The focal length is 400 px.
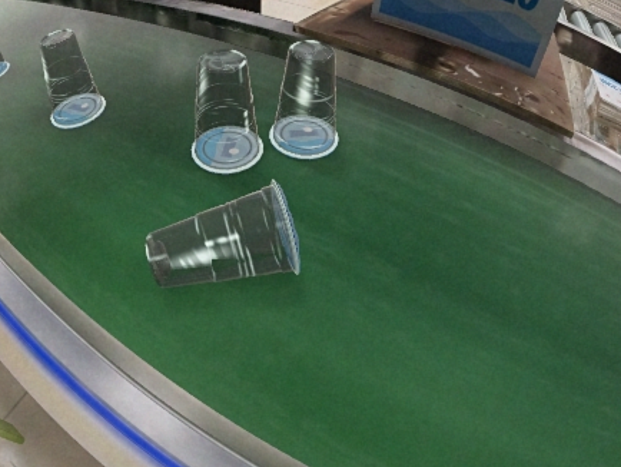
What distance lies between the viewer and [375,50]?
1.262 ft

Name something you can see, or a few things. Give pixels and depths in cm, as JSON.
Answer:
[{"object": "brown board stand", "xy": [395, 40], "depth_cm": 40.8}]

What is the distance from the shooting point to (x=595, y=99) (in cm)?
139.4

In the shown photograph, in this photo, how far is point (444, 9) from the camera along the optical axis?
1.315ft

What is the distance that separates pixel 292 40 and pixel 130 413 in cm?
40.7

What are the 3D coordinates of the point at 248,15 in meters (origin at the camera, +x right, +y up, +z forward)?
(-0.076, 0.275, 0.454)

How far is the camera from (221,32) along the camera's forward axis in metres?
0.461

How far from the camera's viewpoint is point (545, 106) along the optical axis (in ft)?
1.178

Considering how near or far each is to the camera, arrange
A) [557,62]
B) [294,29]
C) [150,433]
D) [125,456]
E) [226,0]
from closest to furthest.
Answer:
[125,456] < [150,433] < [294,29] < [557,62] < [226,0]

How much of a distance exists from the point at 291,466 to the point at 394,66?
1.233 ft

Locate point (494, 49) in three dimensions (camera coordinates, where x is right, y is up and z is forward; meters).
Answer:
(0.218, 0.209, 0.404)

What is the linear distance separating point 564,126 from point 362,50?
0.731ft

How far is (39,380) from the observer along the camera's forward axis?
0.101m

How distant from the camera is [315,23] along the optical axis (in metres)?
0.415

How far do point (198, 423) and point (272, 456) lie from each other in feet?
0.136

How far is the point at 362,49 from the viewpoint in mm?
390

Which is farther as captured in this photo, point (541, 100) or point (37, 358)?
point (541, 100)

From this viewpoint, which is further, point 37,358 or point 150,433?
point 150,433
